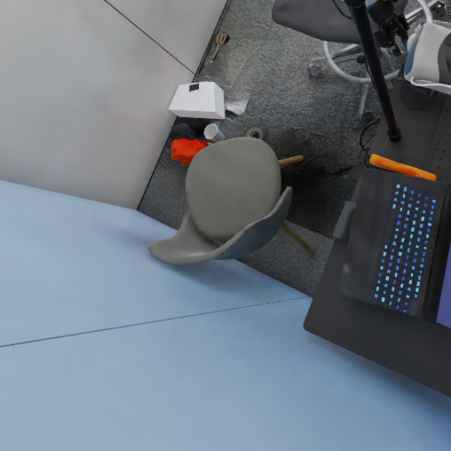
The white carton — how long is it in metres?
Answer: The real-world length of the white carton comes to approximately 0.3 m.
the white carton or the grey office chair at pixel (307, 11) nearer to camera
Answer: Between the white carton and the grey office chair at pixel (307, 11), the one closer to the camera is the grey office chair.
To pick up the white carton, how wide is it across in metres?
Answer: The real width of the white carton is about 0.2 m.
